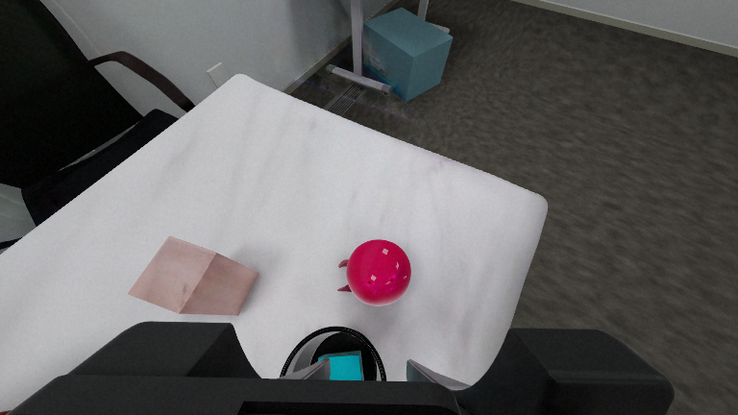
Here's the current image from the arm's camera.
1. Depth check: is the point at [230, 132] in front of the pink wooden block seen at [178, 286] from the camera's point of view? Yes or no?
No.
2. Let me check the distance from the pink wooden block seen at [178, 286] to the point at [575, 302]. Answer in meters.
Straight line: 1.343m.
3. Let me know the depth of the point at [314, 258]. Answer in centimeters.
Estimated at 33.3cm.
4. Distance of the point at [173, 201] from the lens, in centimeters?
37.7cm or so.
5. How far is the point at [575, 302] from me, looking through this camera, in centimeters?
Maybe 97.4cm.
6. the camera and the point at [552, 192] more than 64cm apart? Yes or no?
Yes.
